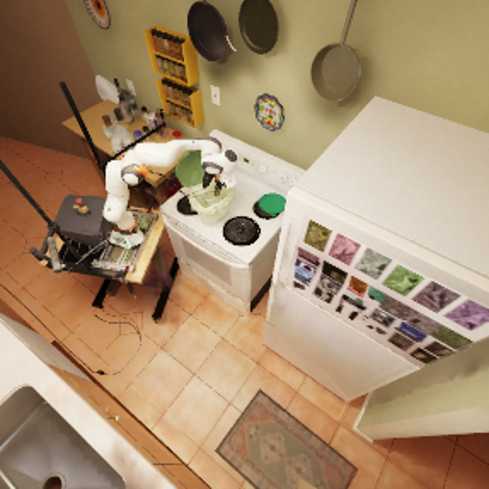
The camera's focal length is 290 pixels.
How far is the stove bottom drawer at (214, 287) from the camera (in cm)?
254.2
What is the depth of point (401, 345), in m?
1.181
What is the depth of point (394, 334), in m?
1.160
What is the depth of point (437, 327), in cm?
98.5
